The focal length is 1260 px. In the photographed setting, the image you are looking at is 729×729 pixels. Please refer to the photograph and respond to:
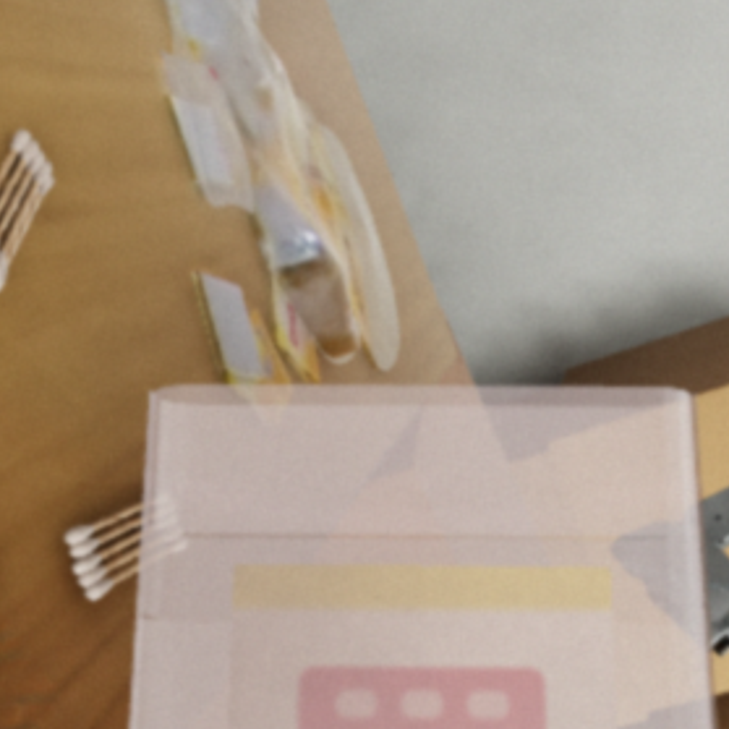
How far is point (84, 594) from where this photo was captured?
0.356 meters

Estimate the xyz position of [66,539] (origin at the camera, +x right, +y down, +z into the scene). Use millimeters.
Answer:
(-83, 49, 355)

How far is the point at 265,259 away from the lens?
0.598 meters

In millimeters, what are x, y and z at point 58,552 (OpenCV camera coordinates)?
(-85, 52, 355)

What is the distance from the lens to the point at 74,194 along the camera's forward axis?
1.426 ft

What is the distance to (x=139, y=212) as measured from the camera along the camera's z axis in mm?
482

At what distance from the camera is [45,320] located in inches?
15.31

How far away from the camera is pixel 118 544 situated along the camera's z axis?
14.93 inches

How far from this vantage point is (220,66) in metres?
0.603

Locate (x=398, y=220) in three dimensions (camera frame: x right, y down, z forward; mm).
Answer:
(25, -106, 922)

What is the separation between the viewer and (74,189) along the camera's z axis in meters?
0.436

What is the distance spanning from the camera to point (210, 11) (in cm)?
60.4

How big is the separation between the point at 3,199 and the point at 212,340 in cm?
14.6
